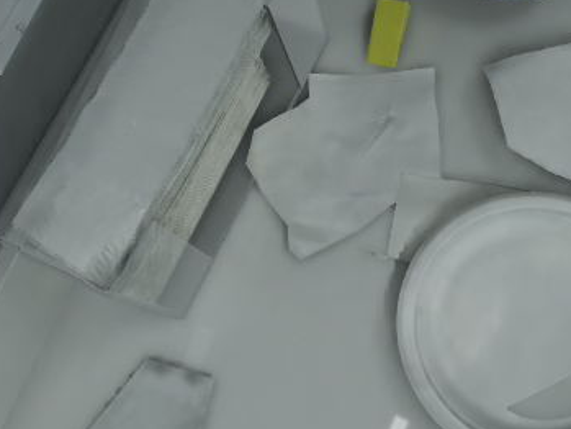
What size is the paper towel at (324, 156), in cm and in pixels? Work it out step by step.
Physical size: about 18.1 cm
Endpoints: (260, 189), (434, 100)
Size in the image = sqrt((434 - 260)^2 + (189 - 100)^2) = 195 px
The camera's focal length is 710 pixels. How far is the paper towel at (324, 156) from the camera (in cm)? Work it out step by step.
Distance = focal length * physical size / size in the image = 710 * 18.1 / 195 = 65.9 cm
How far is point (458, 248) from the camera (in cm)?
60.8
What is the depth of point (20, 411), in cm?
63.9
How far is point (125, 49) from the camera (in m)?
0.532
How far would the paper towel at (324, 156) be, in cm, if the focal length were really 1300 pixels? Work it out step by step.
Distance = focal length * physical size / size in the image = 1300 * 18.1 / 195 = 120.7 cm
